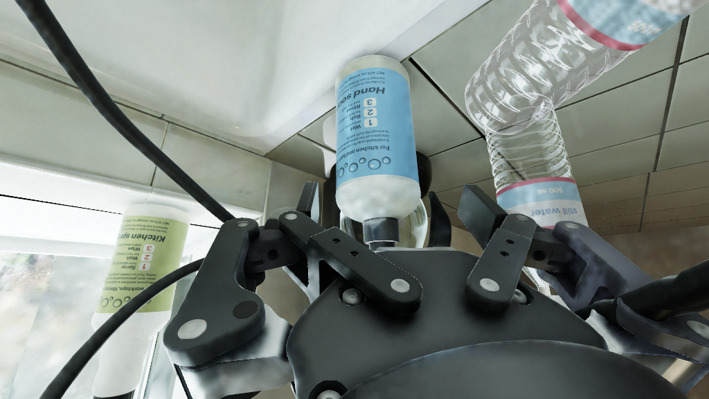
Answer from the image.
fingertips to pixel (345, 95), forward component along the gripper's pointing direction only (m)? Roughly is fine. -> roughly 0.07 m
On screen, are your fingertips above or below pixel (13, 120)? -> below
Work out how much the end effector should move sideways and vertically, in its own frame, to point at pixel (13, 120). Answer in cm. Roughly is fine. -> left 30 cm, up 3 cm
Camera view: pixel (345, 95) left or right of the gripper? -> left
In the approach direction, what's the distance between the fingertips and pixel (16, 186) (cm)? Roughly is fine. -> roughly 10 cm
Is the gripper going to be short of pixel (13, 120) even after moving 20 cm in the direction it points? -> no
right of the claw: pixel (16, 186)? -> no
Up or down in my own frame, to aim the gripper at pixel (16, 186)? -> down
